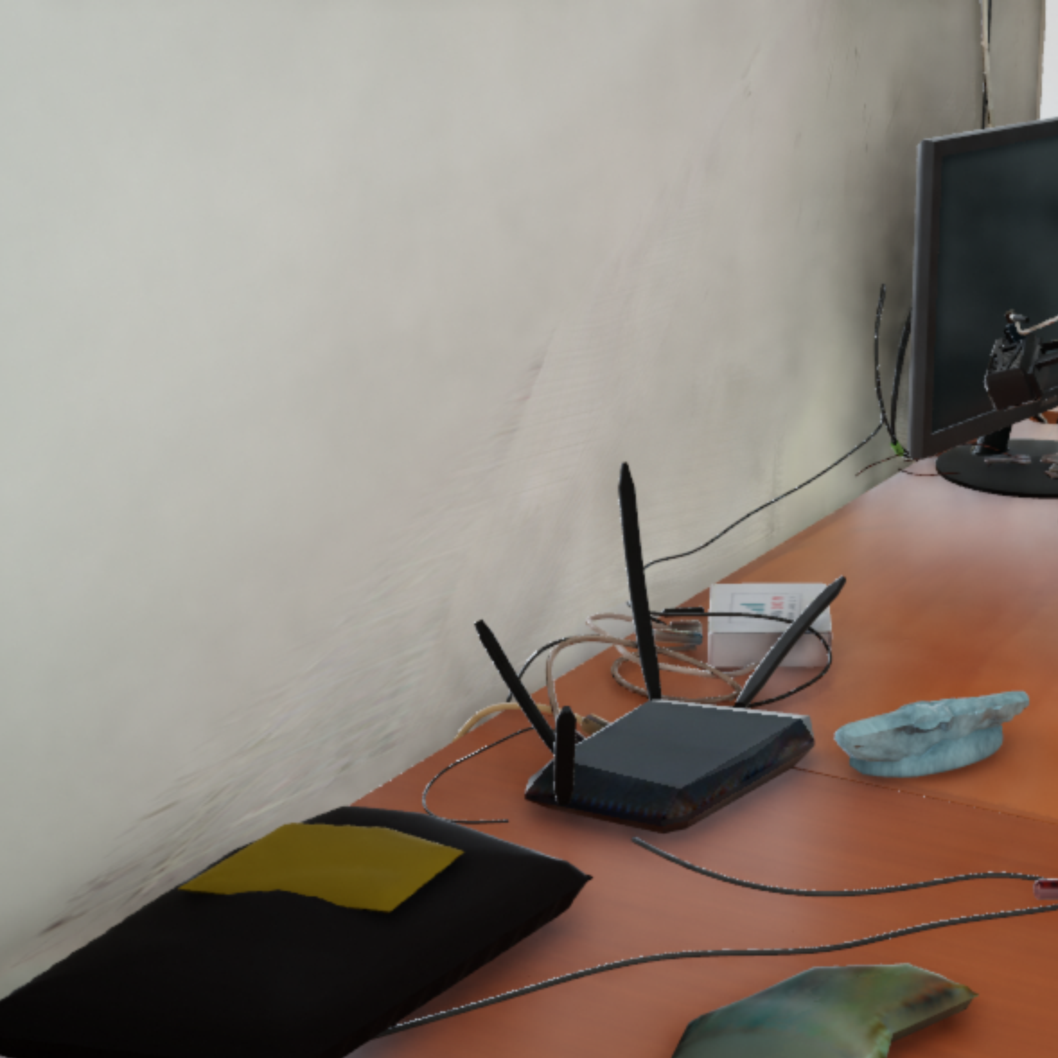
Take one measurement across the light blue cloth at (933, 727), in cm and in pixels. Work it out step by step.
Actual span: about 4.7 cm
Edge pixels: (929, 702), (941, 772)
Span in the image = sqrt((941 - 929)^2 + (772 - 702)^2) = 71 px
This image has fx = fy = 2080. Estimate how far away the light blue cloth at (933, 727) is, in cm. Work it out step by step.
Depth = focal length * actual span / span in the image = 2080 * 4.7 / 71 = 137.7 cm
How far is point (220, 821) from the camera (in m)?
1.250
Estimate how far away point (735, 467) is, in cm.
177.4
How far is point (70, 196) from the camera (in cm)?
106.9
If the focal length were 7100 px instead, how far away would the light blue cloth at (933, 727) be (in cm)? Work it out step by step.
Depth = focal length * actual span / span in the image = 7100 * 4.7 / 71 = 470.0 cm
